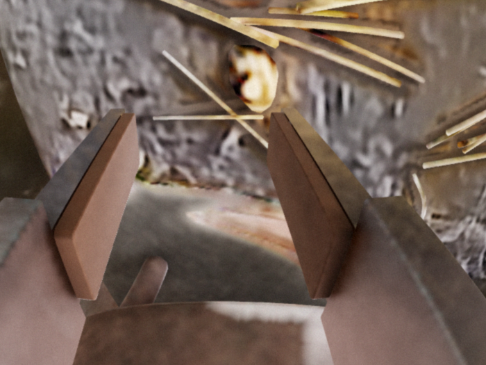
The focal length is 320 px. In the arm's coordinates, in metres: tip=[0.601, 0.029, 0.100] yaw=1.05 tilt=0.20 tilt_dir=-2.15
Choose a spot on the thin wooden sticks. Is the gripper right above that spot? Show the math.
Thin wooden sticks: at (373, 73)
Where the gripper would land: (233, 73)
Gap right in the picture ≈ 0.071 m
Gap up in the picture ≈ 0.005 m
Picture right, in the arm's axes = (cos(yaw), sin(yaw)) = (cos(1.05), sin(1.05)) = (0.498, 0.867)
Picture up, in the arm's axes = (-sin(yaw), cos(yaw)) = (-0.867, 0.498)
Move = gap right × picture right + gap up × picture up = 0.071 × (0.498, 0.867) + 0.005 × (-0.867, 0.498) = (0.031, 0.064) m
New position = tip + move = (0.601, 0.029) + (0.031, 0.064) = (0.632, 0.093) m
Distance to move = √(0.031² + 0.064²) = 0.071 m
Lined up (within 0.02 m)? 0.071 ≥ 0.02, so no
